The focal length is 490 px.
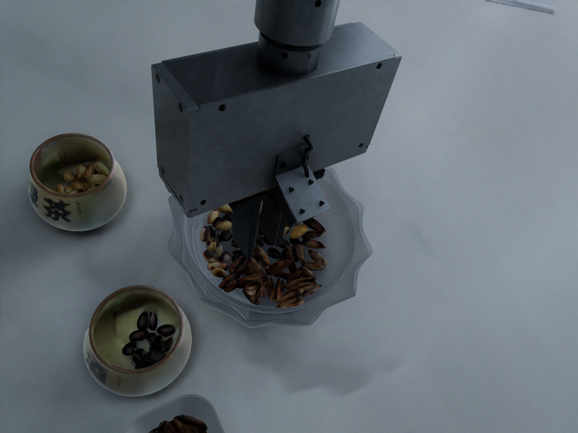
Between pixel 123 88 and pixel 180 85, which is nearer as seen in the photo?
pixel 180 85

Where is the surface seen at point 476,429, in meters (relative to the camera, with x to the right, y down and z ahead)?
(0.167, 0.190, 0.432)

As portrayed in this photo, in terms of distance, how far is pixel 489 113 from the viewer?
655mm

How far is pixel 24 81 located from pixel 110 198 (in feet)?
0.66

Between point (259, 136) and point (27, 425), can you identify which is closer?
point (259, 136)

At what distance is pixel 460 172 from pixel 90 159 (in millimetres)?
415

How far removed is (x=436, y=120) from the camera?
2.050 ft

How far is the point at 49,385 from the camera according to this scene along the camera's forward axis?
0.37 metres

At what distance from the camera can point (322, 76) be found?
0.28 meters

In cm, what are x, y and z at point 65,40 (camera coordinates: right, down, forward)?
(-25.3, -19.9, 55.1)

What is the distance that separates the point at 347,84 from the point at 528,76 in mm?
544

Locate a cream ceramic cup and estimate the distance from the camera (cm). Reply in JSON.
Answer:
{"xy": [98, 353], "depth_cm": 33.6}

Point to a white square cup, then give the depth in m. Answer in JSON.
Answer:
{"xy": [197, 401], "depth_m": 0.343}

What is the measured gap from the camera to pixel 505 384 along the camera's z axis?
46.1 cm

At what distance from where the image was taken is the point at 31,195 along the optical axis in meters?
0.41

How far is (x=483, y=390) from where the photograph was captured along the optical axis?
0.45 m

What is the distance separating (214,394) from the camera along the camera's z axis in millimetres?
398

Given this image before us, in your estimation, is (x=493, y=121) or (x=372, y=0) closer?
(x=493, y=121)

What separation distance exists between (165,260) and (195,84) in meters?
0.23
